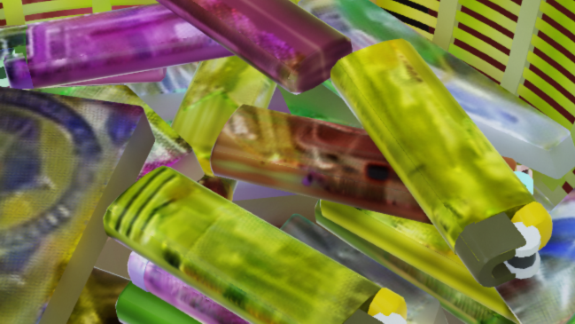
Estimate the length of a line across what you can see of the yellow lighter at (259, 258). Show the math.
Actual size ≈ 2.1 cm
Edge pixels: (231, 311), (277, 228)
Size in pixels = √((277 − 231)² + (311 − 228)²) = 95 px
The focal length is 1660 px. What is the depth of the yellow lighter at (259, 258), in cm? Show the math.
Distance from the camera = focal length × actual size / size in pixels = 1660 × 2.1 / 95 = 36.7 cm
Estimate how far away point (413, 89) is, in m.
0.389
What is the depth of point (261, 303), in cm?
34.5
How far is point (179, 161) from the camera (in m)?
0.397
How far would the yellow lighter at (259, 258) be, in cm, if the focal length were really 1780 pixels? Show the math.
Distance from the camera = focal length × actual size / size in pixels = 1780 × 2.1 / 95 = 39.3 cm
